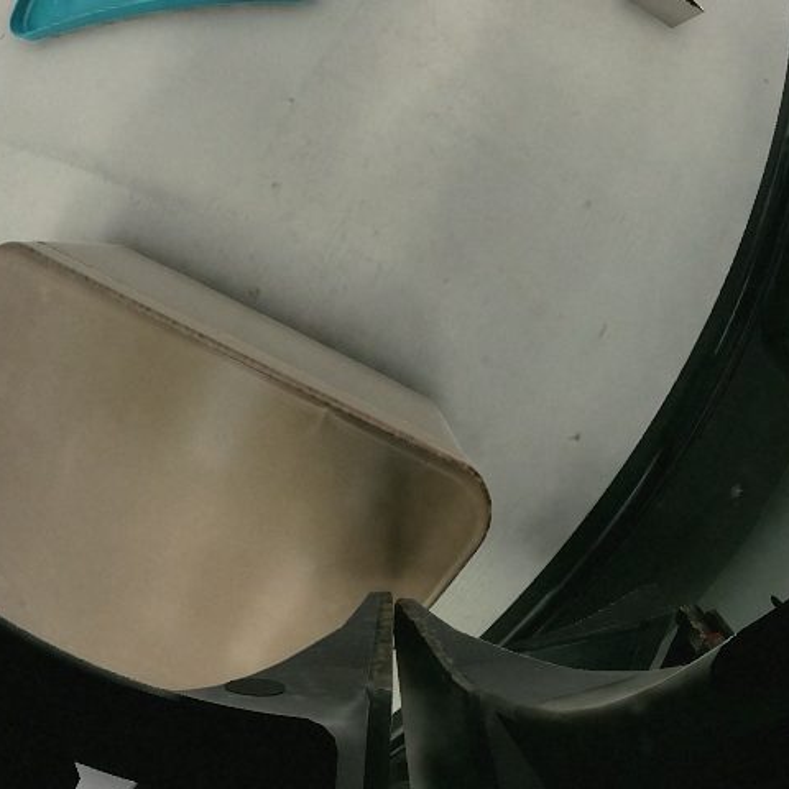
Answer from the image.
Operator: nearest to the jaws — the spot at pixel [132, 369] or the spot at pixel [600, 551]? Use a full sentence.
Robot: When the spot at pixel [132, 369] and the spot at pixel [600, 551] are compared by distance to the fingertips, the closer is the spot at pixel [132, 369].
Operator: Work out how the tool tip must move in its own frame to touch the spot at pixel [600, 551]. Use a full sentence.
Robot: The fingertips will meet the spot at pixel [600, 551] after a gripper-frame move of 0.128 m right, 0.083 m down and 0.081 m forward.
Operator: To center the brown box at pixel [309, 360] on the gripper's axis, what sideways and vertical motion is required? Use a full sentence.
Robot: The alignment correction needed for the brown box at pixel [309, 360] in the tool frame is 0.025 m left and 0.045 m up.
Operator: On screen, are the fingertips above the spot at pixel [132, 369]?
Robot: No.
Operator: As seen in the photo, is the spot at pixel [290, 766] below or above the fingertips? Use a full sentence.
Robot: The spot at pixel [290, 766] appears below the fingertips in the photo.
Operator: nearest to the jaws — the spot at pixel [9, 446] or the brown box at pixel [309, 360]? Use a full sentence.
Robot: When the spot at pixel [9, 446] and the brown box are compared by distance to the fingertips, the closer is the brown box.
